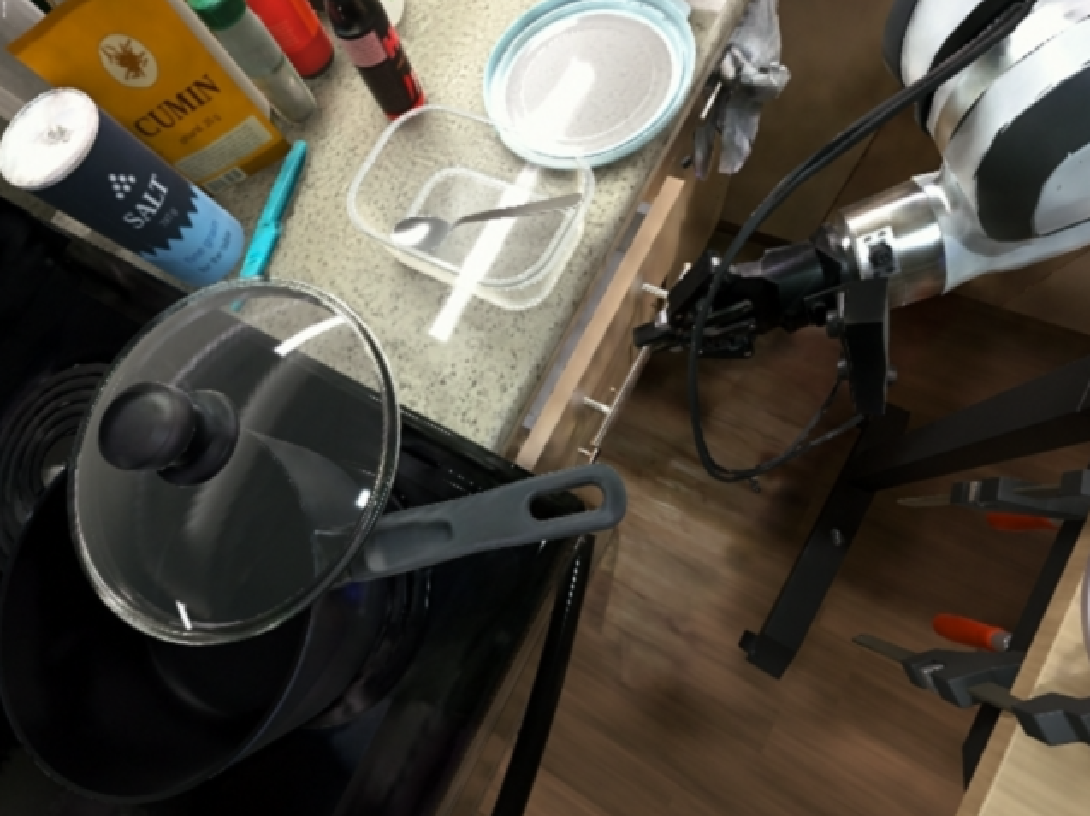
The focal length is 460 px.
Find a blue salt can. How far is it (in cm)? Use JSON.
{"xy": [112, 178], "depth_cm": 35.3}
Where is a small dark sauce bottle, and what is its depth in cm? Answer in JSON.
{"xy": [389, 84], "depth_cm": 41.9}
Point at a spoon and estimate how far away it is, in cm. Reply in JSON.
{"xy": [413, 231], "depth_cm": 42.4}
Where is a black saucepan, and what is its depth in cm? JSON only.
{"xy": [89, 688], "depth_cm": 27.1}
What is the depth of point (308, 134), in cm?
48.2
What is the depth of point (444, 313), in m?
0.406
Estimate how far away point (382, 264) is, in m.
0.430
